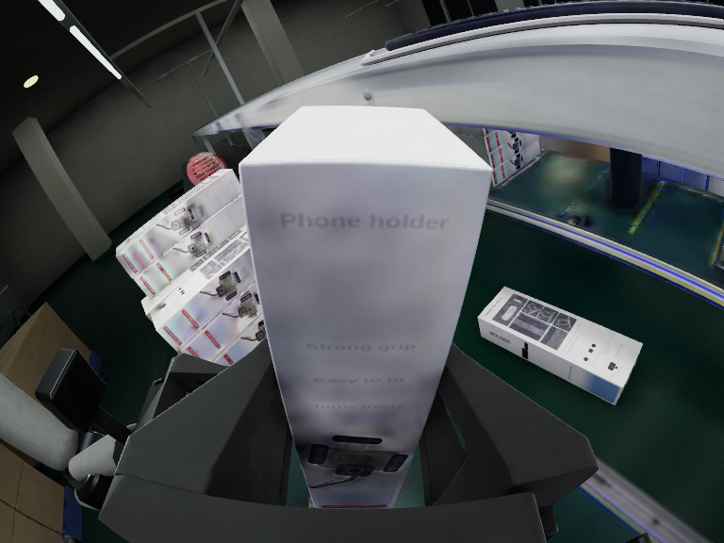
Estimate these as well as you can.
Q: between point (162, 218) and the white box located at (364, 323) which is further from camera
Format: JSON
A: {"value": "point (162, 218)"}
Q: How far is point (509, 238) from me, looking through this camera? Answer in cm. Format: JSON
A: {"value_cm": 57.3}
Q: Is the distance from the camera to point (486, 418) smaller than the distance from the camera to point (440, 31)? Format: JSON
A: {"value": true}
